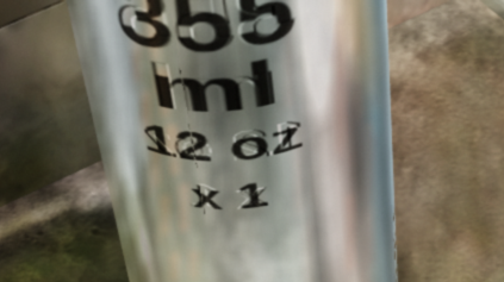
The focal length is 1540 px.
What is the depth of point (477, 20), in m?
0.405
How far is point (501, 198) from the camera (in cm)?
35.9
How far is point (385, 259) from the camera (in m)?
0.311
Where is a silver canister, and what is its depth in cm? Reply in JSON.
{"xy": [249, 127], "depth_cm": 26.4}
